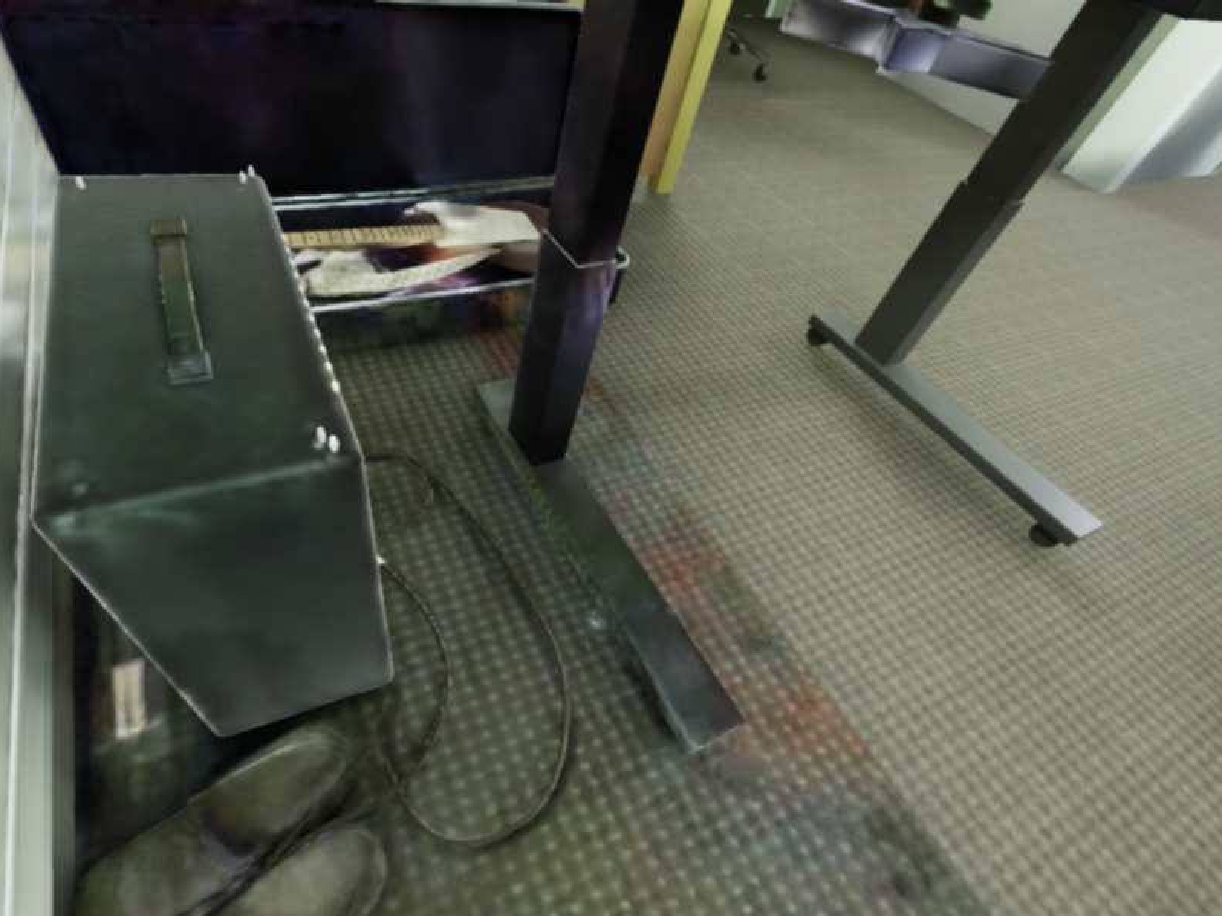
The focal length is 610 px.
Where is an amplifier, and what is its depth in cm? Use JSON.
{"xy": [259, 516], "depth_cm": 45.9}
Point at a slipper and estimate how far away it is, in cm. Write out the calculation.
Position in the image: (289, 776)
Edges: (185, 807), (236, 882)
Size in the image = sqrt((236 - 185)^2 + (882 - 807)^2) = 91 px
Physical size: about 9.8 cm
Distance from the camera = focal length * physical size / size in the image = 610 * 9.8 / 91 = 65.7 cm
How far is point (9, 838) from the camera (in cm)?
43.1
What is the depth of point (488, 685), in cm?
80.6
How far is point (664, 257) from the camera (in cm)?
159.8
